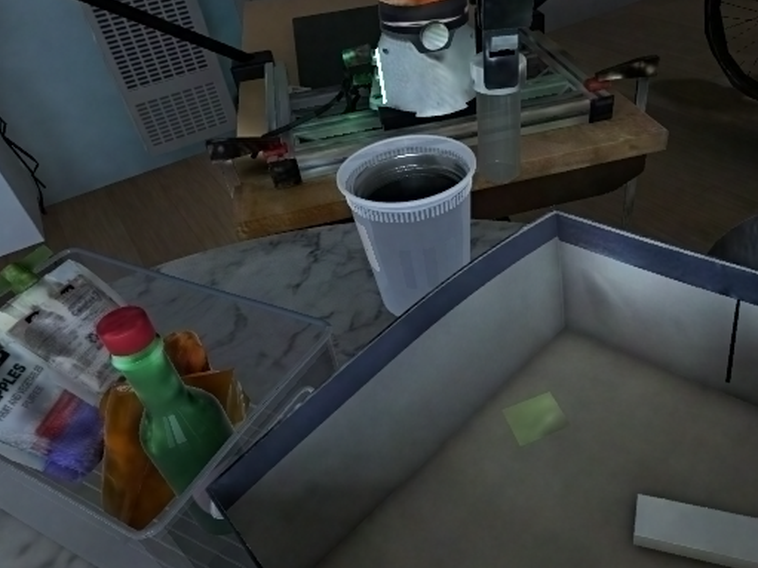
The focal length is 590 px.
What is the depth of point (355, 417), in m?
0.358
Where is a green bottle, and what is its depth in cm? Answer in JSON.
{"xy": [175, 433], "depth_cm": 33.0}
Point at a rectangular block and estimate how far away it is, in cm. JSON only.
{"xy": [680, 525], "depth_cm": 34.9}
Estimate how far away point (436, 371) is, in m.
0.408
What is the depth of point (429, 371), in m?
0.402
